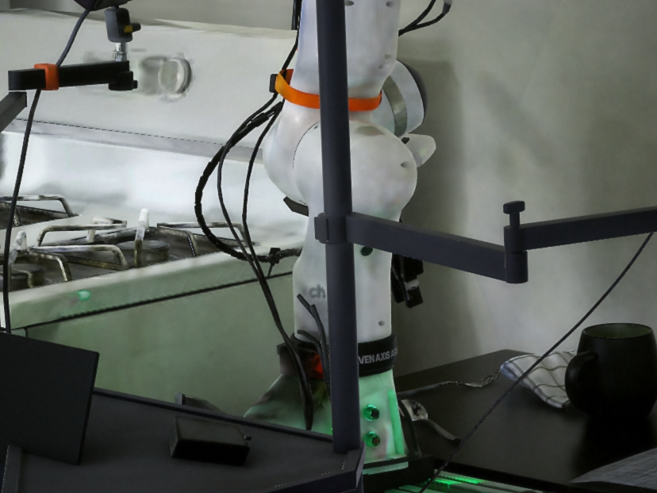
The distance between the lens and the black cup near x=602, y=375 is 13 ft.
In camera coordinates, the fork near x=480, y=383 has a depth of 14 ft.
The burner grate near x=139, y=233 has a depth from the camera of 14 ft.
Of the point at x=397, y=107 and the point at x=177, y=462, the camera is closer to the point at x=177, y=462.
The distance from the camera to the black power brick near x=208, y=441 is 11 ft.
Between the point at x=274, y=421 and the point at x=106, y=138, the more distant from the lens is the point at x=106, y=138.
